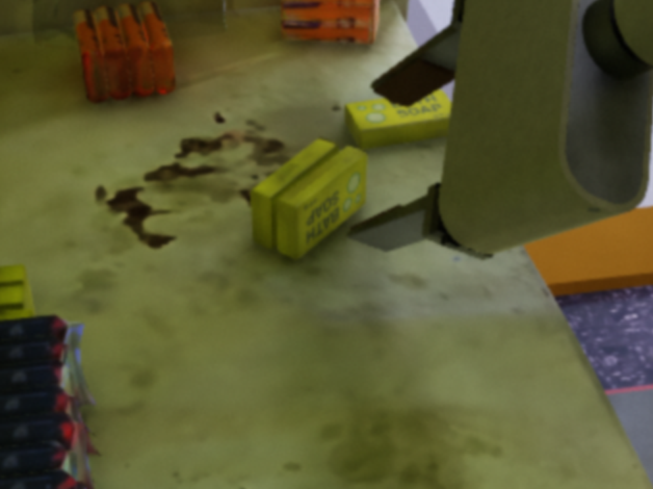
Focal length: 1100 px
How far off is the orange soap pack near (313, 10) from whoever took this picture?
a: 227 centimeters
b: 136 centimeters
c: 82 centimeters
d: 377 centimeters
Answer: c
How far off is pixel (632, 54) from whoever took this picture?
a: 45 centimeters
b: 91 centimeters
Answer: a
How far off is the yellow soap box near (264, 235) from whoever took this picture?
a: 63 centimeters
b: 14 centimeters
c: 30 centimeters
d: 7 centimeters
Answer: a
